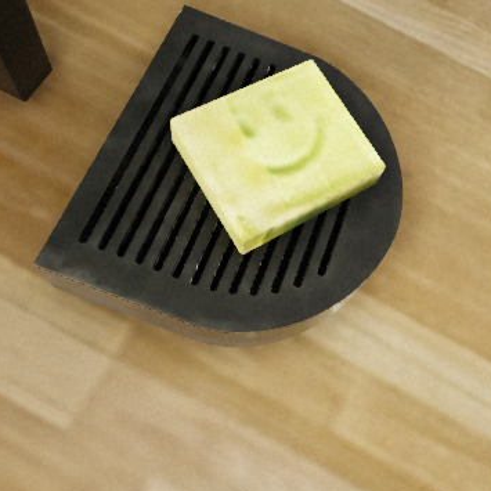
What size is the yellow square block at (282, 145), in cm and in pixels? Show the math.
Actual size ≈ 6.1 cm
Edge pixels: (202, 190), (348, 110)
Size in the image = √((348 - 202)² + (190 - 110)²) = 166 px
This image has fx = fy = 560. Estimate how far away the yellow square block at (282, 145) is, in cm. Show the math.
Distance = focal length × actual size / size in the image = 560 × 6.1 / 166 = 20.6 cm
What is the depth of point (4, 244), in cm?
20.8
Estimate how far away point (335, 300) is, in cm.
19.0
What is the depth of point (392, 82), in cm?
26.6
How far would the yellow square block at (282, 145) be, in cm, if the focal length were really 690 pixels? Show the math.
Distance = focal length × actual size / size in the image = 690 × 6.1 / 166 = 25.4 cm
